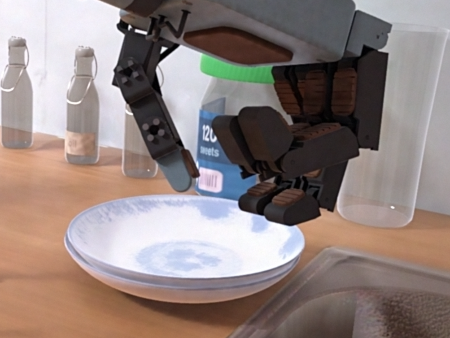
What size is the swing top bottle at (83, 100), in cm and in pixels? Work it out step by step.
Physical size ≈ 15.4 cm
Edge pixels: (81, 165), (85, 46)
Size in pixels = √((85 - 81)² + (165 - 46)²) = 119 px
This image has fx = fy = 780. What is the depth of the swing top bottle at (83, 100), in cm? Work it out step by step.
Distance from the camera = focal length · physical size / size in pixels = 780 · 15.4 / 119 = 100.9 cm
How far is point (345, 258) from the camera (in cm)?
75.5
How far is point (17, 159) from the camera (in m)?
1.034
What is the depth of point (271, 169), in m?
0.399
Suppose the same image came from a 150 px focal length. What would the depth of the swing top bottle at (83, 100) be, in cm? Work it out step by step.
Distance from the camera = focal length · physical size / size in pixels = 150 · 15.4 / 119 = 19.4 cm
